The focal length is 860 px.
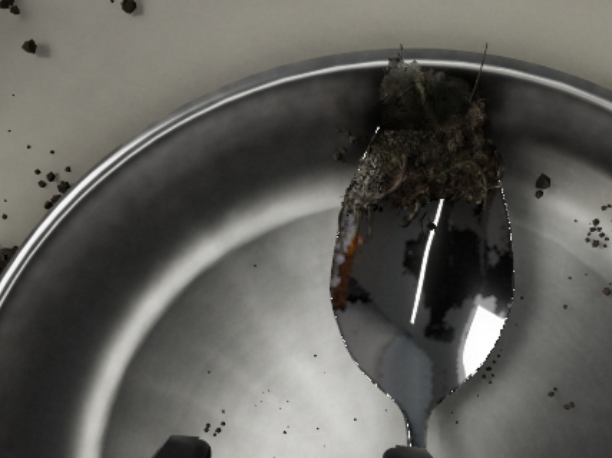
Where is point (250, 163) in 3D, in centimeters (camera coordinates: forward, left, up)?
(18.8, 1.2, 1.4)

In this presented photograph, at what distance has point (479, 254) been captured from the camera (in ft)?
0.62

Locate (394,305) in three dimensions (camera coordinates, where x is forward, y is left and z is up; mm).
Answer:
(193, -20, -17)

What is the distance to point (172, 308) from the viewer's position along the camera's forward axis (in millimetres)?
195

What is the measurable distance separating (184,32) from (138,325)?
6.7cm

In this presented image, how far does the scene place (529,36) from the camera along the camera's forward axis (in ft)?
0.63

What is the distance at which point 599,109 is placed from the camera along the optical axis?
177mm

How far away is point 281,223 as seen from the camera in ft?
0.64

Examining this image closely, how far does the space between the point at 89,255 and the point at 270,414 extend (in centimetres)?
5.5

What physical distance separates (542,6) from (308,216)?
7.0cm

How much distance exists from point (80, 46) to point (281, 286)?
7.1 centimetres

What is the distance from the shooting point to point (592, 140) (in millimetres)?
184

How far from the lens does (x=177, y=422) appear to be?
19.7 centimetres

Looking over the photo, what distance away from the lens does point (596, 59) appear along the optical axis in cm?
19.4
